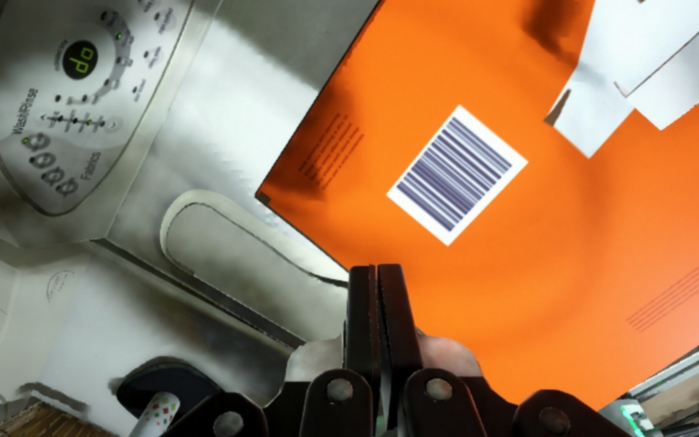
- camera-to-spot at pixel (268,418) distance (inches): 3
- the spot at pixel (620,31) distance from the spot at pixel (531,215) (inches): 2
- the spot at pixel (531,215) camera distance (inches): 5
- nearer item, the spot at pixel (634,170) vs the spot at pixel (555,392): spot at pixel (555,392)
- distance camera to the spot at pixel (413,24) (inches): 5
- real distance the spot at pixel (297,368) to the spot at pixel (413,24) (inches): 4
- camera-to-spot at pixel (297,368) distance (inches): 3
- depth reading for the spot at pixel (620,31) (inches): 4
